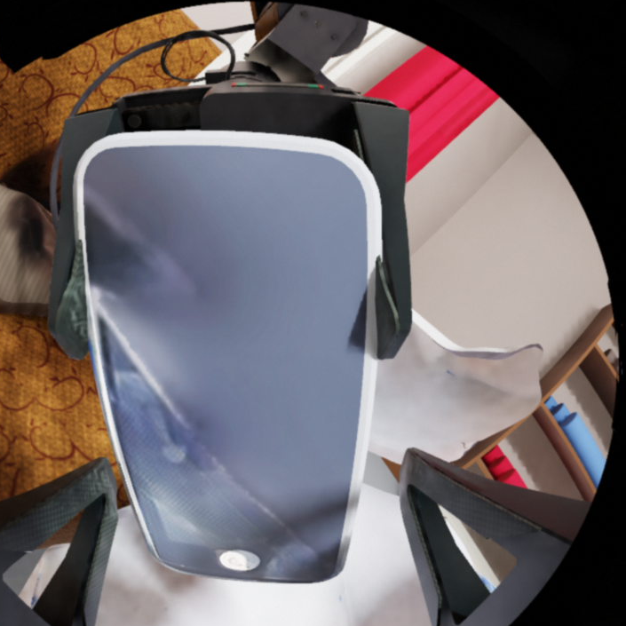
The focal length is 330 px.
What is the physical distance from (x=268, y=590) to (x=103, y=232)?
19.7 cm

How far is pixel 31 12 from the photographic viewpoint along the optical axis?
6mm

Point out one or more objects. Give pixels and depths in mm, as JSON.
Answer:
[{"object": "smartphone", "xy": [189, 318], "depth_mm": 70}]

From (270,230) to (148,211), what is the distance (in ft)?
0.090

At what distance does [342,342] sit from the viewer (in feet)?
0.251

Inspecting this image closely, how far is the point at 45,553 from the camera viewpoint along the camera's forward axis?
0.092 meters

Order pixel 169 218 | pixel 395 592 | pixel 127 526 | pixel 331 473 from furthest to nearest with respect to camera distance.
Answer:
pixel 395 592 > pixel 127 526 > pixel 331 473 > pixel 169 218

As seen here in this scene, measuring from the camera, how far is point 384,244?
75 millimetres

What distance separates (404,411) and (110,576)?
29.8 centimetres

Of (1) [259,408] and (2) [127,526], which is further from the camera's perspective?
(2) [127,526]

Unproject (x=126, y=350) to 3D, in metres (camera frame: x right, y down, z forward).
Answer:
(-0.044, 0.009, 0.070)

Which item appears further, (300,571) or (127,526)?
(127,526)

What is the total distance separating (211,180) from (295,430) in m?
0.063

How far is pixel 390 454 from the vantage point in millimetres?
431

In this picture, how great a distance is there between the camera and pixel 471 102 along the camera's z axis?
26.53 inches

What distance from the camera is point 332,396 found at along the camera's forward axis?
7.9 cm

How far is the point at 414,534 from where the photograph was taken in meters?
0.083

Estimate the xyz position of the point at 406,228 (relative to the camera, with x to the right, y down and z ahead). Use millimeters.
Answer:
(23, -20, 78)
